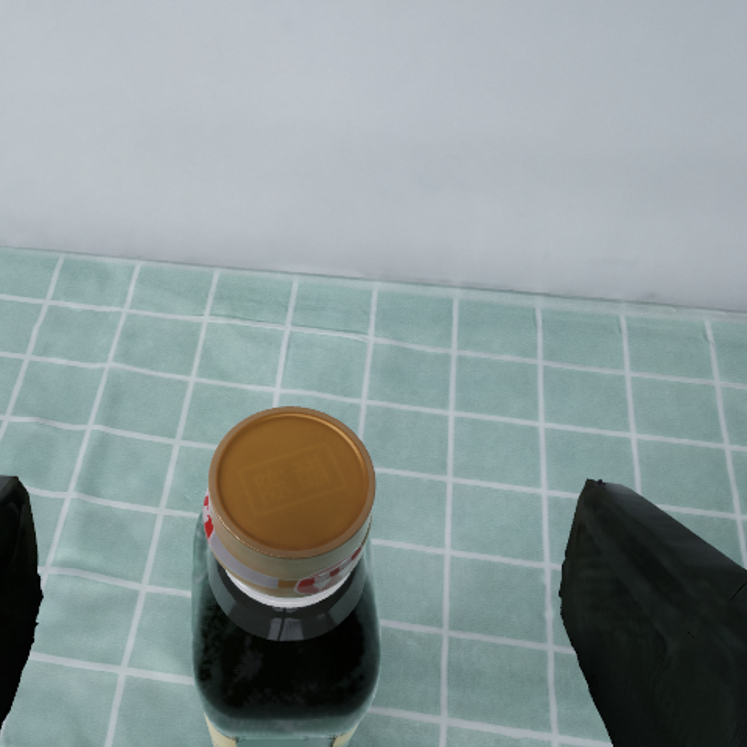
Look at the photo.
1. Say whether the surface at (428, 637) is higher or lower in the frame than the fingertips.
lower
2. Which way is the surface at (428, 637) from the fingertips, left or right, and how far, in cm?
6.7 to the right
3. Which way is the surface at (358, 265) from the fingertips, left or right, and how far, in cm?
4.5 to the right
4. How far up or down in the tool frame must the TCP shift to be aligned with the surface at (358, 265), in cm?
8.4 down
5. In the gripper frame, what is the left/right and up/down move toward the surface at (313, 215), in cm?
1.7 to the right; 4.9 down
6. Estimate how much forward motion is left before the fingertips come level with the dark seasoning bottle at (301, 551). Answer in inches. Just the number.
1.0
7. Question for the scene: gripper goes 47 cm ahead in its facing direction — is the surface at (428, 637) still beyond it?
no
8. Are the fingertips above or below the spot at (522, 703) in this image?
above
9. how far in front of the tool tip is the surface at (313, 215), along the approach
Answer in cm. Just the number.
36.1
